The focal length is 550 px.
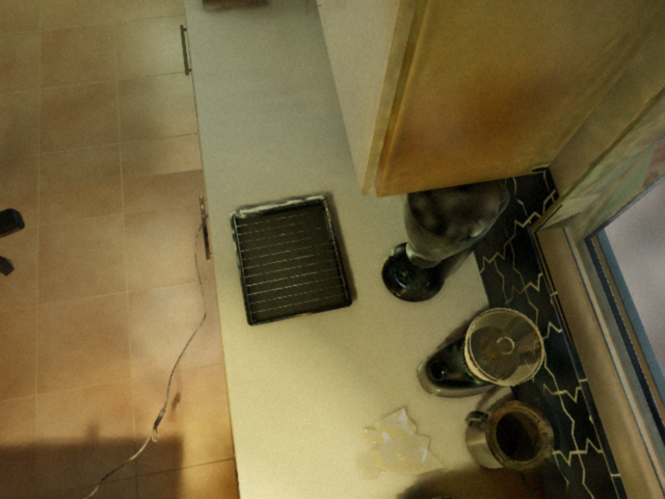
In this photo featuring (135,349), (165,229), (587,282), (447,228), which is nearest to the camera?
(447,228)

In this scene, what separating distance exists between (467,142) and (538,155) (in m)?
0.16

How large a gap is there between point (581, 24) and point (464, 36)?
138mm

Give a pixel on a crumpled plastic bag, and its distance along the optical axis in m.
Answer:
(384, 447), 1.190 m

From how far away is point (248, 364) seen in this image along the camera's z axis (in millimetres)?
1259

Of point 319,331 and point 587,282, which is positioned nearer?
point 587,282

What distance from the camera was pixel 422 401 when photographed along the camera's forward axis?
124.2 cm

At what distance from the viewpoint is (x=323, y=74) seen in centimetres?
156.1

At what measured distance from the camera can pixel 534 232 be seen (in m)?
1.04

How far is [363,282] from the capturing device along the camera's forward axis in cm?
134.0

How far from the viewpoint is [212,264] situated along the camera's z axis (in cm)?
232.1

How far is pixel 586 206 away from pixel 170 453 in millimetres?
1722

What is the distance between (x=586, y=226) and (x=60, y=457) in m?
1.97

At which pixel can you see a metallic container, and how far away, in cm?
[491, 436], 104.8 cm

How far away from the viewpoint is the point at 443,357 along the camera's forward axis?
3.717ft

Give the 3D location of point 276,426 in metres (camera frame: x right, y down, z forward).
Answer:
(-0.122, 0.390, 1.212)

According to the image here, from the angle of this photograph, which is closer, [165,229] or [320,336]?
[320,336]

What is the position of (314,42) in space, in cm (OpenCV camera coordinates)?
(-5.3, -60.3, 160.1)

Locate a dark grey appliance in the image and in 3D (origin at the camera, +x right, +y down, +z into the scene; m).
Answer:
(441, 219), at (0.187, -0.051, 0.946)

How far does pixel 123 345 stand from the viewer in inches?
86.00
